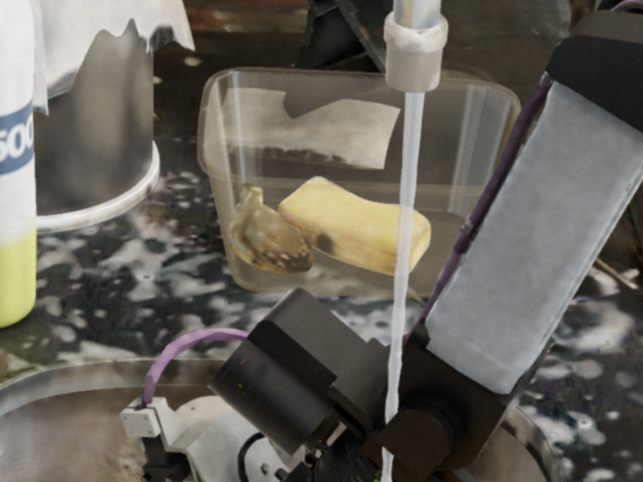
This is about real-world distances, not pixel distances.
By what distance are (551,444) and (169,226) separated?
0.305 m

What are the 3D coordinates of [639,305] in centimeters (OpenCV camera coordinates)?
(19.1, 3.8, 132.2)

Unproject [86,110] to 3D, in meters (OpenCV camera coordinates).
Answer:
(-0.141, -0.079, 1.329)

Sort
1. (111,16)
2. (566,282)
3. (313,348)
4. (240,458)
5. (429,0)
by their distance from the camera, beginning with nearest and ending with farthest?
1. (429,0)
2. (566,282)
3. (313,348)
4. (240,458)
5. (111,16)

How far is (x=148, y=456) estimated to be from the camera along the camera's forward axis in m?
1.213

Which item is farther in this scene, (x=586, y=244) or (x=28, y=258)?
(x=28, y=258)

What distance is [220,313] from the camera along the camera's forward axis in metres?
1.295

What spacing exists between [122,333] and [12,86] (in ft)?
0.552

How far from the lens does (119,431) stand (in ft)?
4.222

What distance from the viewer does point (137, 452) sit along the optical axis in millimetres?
1296

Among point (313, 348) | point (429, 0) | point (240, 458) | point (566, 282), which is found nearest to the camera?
point (429, 0)

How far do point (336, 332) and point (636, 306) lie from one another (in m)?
0.253

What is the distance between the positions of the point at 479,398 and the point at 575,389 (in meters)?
0.188

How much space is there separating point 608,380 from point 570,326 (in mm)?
56

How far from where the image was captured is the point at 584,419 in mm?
1222

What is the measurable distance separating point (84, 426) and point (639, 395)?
319mm

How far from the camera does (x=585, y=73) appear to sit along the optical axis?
0.946 metres

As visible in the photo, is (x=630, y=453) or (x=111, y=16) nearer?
(x=630, y=453)

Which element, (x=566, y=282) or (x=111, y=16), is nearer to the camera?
(x=566, y=282)

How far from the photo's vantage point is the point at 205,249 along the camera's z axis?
1.354 m

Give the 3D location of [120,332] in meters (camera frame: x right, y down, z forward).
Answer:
(-0.116, 0.053, 1.273)

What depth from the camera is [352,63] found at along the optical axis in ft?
4.556

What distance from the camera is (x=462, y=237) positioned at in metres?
1.064
